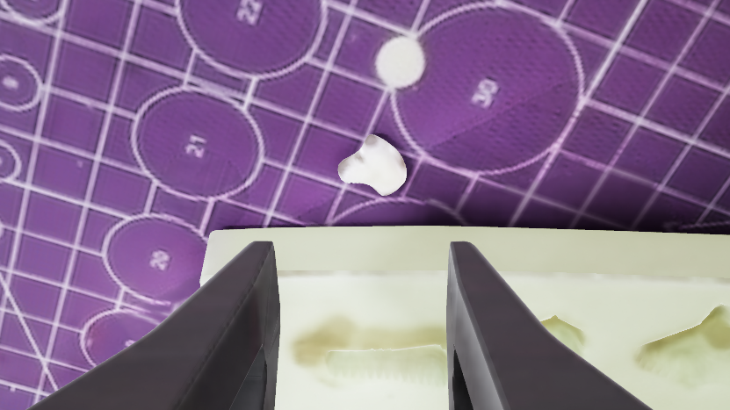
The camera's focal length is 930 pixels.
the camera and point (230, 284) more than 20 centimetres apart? no
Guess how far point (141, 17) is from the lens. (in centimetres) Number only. 14.4
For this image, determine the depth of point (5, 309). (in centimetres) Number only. 17.9
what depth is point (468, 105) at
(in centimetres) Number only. 15.0
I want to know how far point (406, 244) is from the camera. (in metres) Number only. 0.157
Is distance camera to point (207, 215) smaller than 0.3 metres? yes
